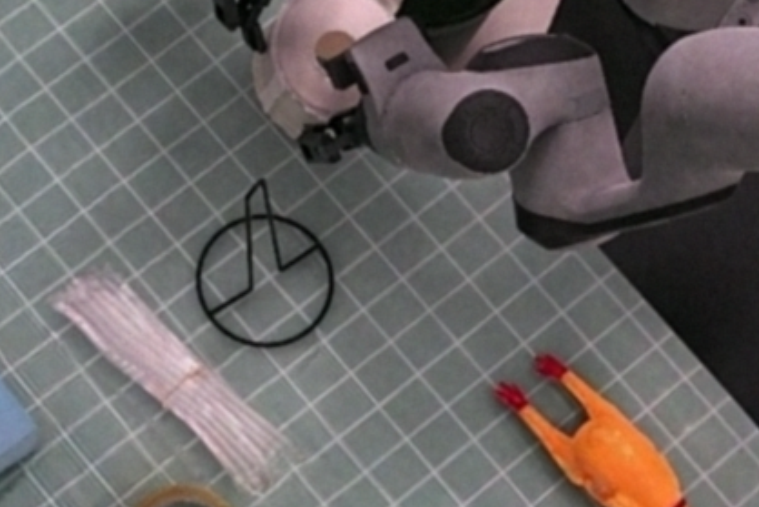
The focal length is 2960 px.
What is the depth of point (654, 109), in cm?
227.7
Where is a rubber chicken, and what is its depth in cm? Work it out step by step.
Location: (616, 471)
Edges: (574, 481), (628, 423)
Apparent size = √((628 - 574)² + (481 - 423)²) = 79 px
True size ≈ 7.1 cm
Depth = focal length × true size / apparent size = 2960 × 7.1 / 79 = 266.0 cm
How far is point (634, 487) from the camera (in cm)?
261.2
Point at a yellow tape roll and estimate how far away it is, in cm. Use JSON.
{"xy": [198, 500], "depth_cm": 259.4}
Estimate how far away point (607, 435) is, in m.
2.63
